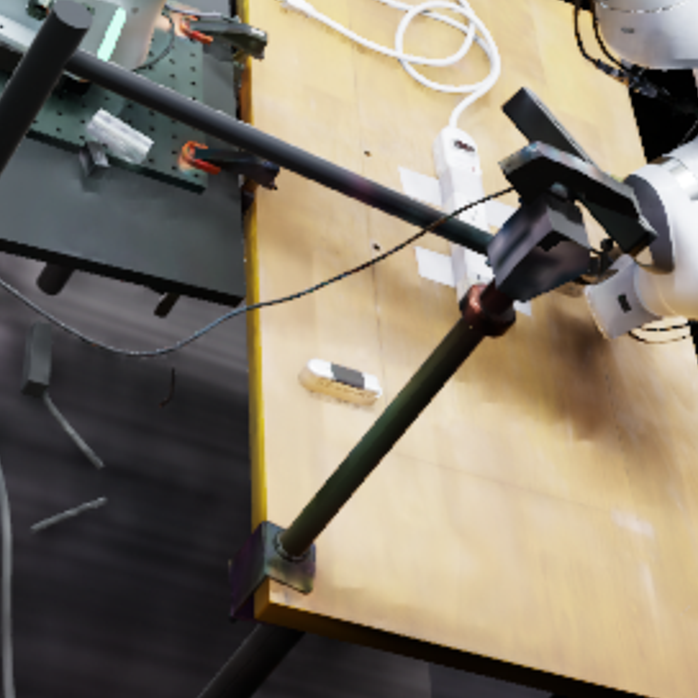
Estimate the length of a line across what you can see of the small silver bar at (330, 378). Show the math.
Real size ≈ 8.7 cm
Opposite edges: (300, 370), (381, 393)
Size in the image = √((381 − 300)² + (393 − 370)²) = 84 px
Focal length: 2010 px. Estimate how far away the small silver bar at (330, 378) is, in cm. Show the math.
Distance from the camera = focal length × real size / size in the image = 2010 × 8.7 / 84 = 208.2 cm
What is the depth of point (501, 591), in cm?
195.8
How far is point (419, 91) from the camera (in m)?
2.525
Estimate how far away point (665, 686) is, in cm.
199.5
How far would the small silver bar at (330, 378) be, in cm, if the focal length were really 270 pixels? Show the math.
Distance from the camera = focal length × real size / size in the image = 270 × 8.7 / 84 = 28.0 cm
